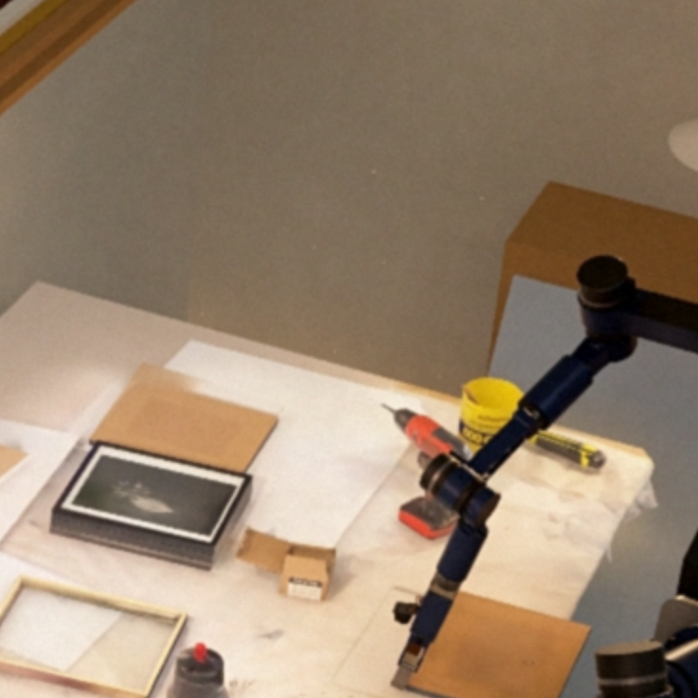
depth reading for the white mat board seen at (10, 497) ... 4.5 meters
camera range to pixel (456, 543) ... 4.0 meters
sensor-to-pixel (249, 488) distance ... 4.5 meters
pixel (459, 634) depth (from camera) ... 4.3 meters
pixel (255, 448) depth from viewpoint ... 4.6 meters
